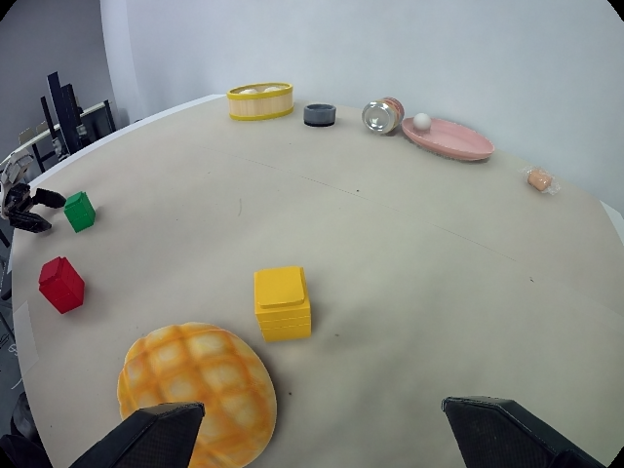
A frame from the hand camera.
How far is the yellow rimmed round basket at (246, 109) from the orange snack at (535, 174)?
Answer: around 59.8 cm
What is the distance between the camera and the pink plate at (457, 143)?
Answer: around 44.8 cm
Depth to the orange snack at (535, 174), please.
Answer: around 32.4 cm
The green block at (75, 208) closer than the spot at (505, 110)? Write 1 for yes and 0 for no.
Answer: 1
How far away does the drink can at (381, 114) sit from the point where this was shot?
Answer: around 43.8 cm
